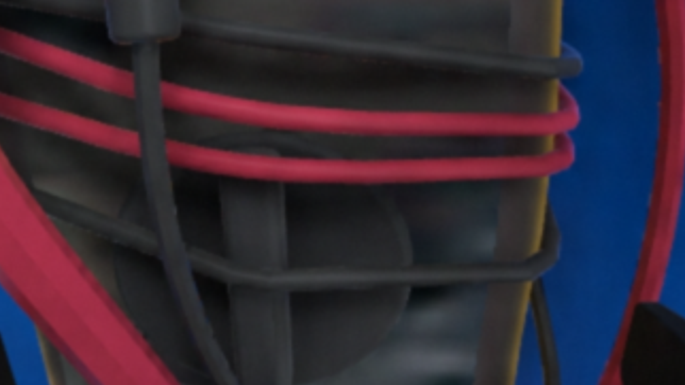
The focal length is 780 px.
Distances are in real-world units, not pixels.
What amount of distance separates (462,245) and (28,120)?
61 mm

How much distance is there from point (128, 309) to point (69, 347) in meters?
0.028

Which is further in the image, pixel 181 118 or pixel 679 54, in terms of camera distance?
pixel 679 54

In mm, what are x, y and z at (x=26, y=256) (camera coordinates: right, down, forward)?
(-33, 7, 80)

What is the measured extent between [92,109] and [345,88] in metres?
0.034

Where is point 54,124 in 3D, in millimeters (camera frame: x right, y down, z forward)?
(-36, -9, 95)

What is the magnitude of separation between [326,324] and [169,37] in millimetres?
54

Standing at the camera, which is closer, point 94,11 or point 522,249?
point 94,11

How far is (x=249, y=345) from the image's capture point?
0.111 metres

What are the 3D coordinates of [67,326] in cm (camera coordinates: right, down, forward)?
(-3.1, 1.5, 8.6)

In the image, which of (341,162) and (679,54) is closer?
(341,162)

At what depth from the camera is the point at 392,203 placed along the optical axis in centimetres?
10.8

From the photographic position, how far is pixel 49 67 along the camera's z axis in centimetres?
9.0

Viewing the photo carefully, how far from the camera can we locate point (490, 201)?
0.355 feet

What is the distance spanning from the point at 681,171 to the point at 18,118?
103 mm

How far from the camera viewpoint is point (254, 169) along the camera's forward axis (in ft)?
0.302

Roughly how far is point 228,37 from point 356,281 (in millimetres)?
37

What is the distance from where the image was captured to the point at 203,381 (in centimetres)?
12.7

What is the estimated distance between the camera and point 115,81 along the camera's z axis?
0.087 meters

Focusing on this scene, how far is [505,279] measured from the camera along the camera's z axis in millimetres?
112

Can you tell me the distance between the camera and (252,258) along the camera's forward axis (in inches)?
4.09
